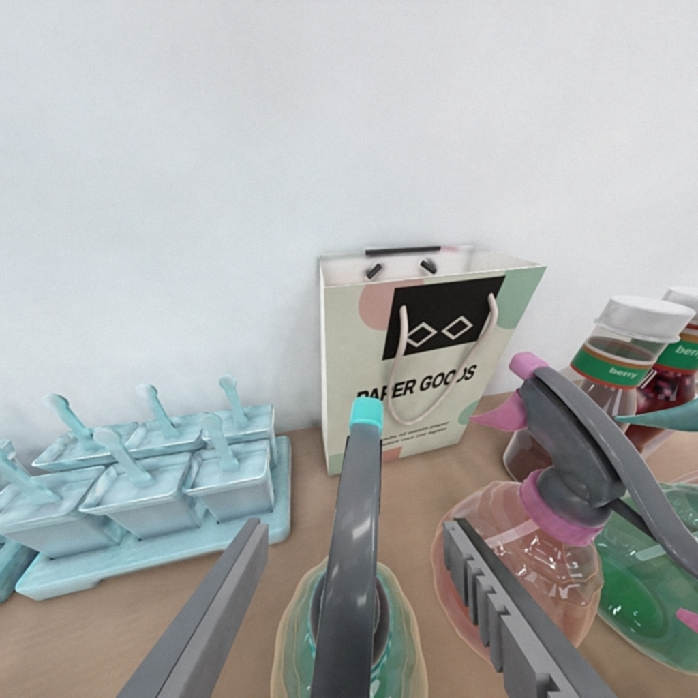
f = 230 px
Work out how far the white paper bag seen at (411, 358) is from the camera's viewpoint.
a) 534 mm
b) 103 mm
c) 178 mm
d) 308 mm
c) 178 mm
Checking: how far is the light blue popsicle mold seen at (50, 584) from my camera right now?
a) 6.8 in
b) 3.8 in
a) 6.8 in
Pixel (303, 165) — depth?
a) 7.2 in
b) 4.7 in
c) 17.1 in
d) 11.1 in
a) 7.2 in
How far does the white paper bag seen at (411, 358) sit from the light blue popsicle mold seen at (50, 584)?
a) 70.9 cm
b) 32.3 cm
b) 32.3 cm
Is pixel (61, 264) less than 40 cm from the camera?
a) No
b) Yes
b) Yes
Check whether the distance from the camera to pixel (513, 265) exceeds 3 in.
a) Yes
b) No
a) Yes
